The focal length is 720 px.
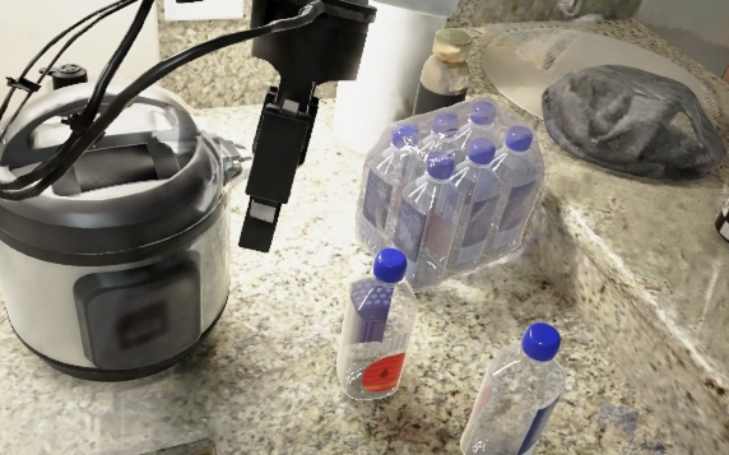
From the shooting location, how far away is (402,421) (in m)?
0.747

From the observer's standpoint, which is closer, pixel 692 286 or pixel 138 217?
pixel 138 217

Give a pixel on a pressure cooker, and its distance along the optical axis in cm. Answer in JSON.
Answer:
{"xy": [122, 332], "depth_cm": 65.4}

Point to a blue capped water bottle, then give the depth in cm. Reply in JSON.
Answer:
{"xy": [502, 430], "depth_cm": 66.0}

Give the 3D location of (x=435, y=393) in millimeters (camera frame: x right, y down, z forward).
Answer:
(77, 181, 781)

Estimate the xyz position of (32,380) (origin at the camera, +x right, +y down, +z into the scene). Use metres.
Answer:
(-0.339, 0.156, 0.725)

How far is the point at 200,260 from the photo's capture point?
67.5 centimetres

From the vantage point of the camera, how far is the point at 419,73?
103.7 cm

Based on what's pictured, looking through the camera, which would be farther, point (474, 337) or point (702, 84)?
point (702, 84)

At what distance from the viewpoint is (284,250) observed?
0.926m

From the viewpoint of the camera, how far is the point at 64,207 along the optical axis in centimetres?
59.1

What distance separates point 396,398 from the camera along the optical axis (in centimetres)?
76.9

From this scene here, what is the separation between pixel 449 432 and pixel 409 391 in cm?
6.2

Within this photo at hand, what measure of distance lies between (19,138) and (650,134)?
73.8 centimetres

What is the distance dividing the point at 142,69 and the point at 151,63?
1.6cm

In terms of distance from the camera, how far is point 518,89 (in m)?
1.093

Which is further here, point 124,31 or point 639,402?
point 124,31

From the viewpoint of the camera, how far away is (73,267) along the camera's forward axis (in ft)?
2.008

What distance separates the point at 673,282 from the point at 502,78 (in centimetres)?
45.0
